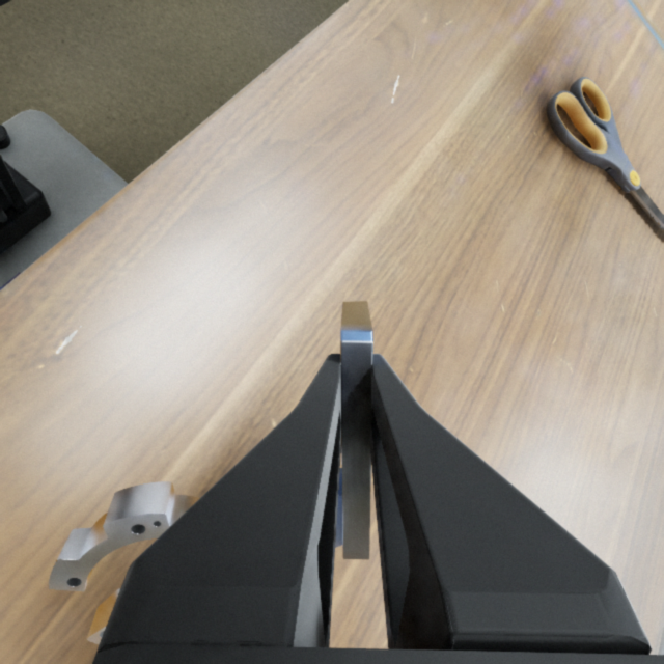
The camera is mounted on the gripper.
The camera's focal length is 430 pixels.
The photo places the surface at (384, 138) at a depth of 29.2 centimeters.
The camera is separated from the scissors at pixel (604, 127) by 38.5 centimeters.
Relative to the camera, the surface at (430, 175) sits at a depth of 30.3 centimeters.
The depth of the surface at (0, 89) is 99.3 centimeters.
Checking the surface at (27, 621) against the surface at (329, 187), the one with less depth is the surface at (27, 621).
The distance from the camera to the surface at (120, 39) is 113.2 centimeters.
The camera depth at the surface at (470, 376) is 28.3 centimeters.
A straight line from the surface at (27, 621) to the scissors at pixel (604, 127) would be 52.2 centimeters long.
